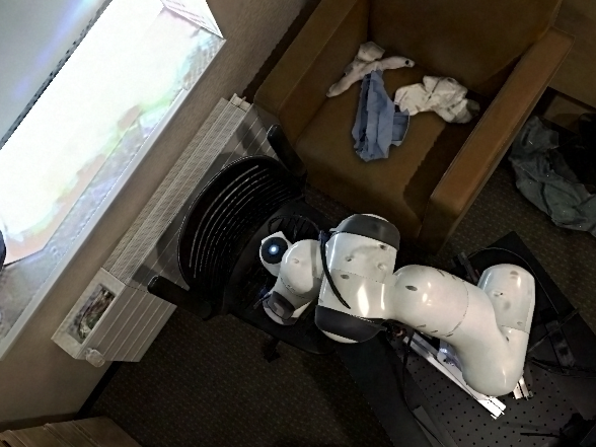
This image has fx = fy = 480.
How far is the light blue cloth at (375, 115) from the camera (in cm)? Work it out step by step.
Physical span ≈ 19.6 cm
Edge pixels: (356, 112), (409, 122)
Span in the image = sqrt((409 - 356)^2 + (122 - 112)^2) = 54 px
Distance from the camera = focal length * physical span / span in the image = 480 * 19.6 / 54 = 174.2 cm
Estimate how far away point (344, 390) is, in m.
2.07
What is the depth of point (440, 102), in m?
1.73
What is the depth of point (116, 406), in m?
2.21
